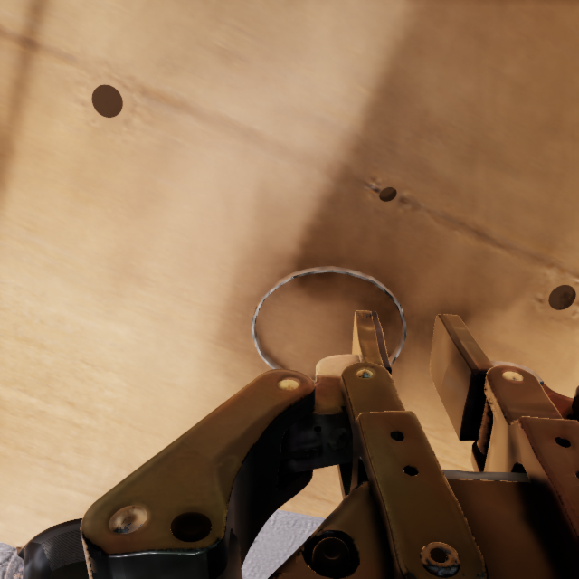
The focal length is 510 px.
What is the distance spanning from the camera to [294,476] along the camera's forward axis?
0.389 ft

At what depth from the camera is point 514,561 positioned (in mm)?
76

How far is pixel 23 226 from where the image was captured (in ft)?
0.56

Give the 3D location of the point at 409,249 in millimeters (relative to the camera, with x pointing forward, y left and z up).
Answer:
(168, -39, 13)

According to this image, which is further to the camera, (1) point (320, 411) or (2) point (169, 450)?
(1) point (320, 411)

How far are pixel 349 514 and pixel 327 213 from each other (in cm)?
10.1

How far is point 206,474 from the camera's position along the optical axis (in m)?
0.09

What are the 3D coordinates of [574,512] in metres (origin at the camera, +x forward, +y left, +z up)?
(0.076, -0.042, -0.033)

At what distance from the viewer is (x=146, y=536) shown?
0.08 meters

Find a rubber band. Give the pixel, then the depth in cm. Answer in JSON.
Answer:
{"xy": [400, 342], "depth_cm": 17.7}

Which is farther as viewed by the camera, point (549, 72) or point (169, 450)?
point (549, 72)

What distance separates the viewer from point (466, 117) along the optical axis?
6.01 inches

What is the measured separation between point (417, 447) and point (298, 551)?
0.088 feet

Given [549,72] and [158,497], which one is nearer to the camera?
[158,497]

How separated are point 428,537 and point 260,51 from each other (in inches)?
5.20

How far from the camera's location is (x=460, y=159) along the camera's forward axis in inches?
6.18

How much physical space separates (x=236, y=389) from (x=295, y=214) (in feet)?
0.23

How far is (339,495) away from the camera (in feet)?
0.68
